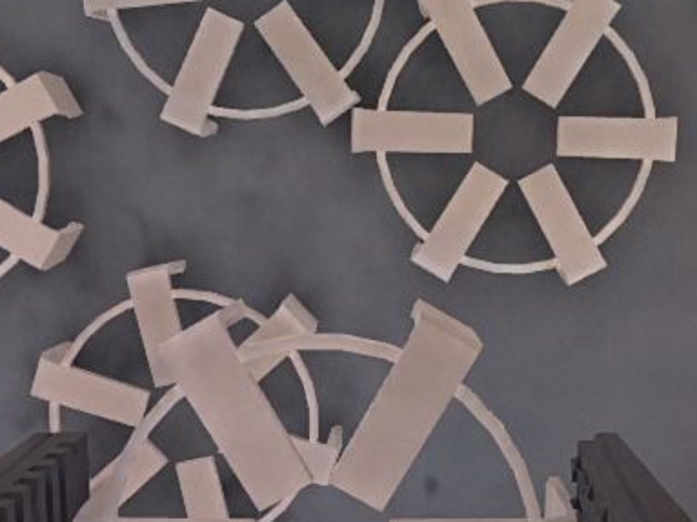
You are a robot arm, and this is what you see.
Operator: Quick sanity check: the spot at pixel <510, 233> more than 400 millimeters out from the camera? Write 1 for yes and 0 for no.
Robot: 0
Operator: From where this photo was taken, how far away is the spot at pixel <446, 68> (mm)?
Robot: It's 193 millimeters away.
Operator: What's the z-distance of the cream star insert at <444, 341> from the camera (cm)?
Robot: About 11.1 centimeters.
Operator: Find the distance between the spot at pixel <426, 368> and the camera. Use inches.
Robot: I'd estimate 4.4 inches.
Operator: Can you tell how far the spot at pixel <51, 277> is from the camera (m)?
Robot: I'd say 0.206 meters.
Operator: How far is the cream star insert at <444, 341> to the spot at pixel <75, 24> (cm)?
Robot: Estimated: 12.5 centimeters.
